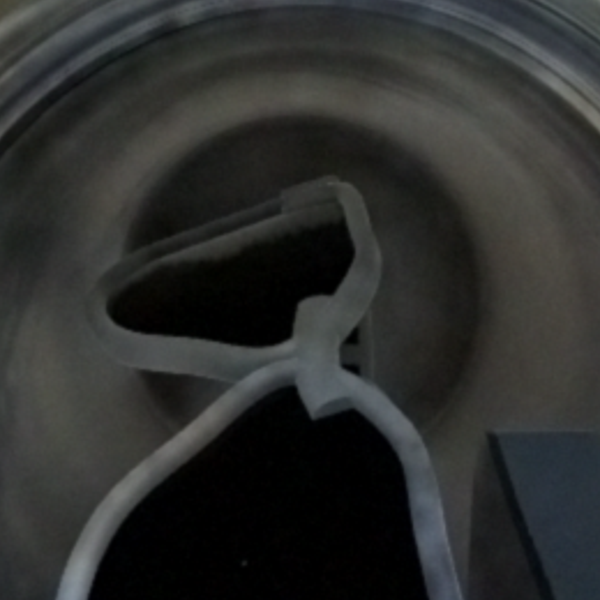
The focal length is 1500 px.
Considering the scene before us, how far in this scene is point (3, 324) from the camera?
0.192 metres

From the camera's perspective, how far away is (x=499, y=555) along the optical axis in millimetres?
68

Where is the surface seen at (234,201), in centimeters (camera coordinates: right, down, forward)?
(-1.1, -1.7, 25.3)

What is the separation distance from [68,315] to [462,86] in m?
0.078

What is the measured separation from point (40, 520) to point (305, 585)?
0.155 feet

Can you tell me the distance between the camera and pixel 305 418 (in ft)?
0.593

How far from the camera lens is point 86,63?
0.151 m

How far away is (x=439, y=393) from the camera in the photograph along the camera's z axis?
0.259 m

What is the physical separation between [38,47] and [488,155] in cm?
8.3

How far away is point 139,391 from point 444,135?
7.3 centimetres

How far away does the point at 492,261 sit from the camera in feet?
0.802

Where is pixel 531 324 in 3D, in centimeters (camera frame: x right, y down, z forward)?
(3.5, 0.4, 22.5)

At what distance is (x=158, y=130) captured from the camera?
8.48 inches

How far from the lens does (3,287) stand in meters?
0.188

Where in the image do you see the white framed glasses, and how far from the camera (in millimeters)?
(275, 460), 176 millimeters
